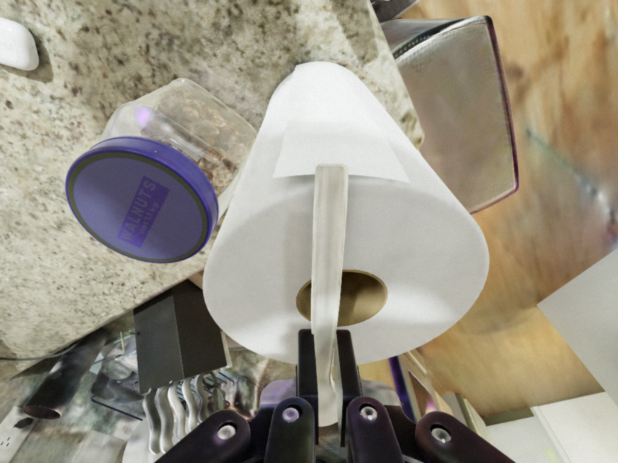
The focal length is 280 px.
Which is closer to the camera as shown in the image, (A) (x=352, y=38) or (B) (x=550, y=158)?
(A) (x=352, y=38)

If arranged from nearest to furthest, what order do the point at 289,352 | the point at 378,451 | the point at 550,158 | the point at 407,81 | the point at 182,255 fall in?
the point at 378,451
the point at 289,352
the point at 182,255
the point at 407,81
the point at 550,158

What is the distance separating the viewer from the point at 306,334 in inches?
4.68

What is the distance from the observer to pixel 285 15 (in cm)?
29.4

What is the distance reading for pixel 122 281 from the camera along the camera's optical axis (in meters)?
0.53

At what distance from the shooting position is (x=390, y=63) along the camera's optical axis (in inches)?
12.76

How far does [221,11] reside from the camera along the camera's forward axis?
0.958ft

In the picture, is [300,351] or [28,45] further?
[28,45]

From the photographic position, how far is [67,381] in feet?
2.24

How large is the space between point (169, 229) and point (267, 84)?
20.6 centimetres

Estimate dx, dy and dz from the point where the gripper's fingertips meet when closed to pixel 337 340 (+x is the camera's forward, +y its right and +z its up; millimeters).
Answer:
(-12, 5, 9)

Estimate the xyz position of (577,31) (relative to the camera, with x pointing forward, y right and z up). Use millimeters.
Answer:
(1098, 1039, 777)

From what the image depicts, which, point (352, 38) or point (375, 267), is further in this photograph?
point (352, 38)

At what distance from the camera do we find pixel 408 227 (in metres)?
0.11

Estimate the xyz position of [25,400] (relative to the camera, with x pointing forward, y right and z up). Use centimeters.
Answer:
(78.5, -78.6, -46.7)

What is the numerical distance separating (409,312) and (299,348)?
63 millimetres

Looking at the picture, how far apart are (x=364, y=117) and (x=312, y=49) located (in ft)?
0.67

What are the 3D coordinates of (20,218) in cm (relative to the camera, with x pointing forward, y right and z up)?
(44.5, -45.2, 2.0)

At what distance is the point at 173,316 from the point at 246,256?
567 mm

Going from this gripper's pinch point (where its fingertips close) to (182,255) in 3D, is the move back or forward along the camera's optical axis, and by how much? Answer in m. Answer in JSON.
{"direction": "forward", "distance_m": 0.135}

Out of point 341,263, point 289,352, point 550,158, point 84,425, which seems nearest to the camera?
point 341,263

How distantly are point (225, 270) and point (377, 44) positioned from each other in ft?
1.02

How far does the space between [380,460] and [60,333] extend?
2.691 ft

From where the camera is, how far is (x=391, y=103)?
346mm

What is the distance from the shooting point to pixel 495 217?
1.63m

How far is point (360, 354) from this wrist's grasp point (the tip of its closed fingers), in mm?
49

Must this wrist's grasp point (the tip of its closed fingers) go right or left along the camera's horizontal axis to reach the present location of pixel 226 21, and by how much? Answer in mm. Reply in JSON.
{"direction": "left", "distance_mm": 92}
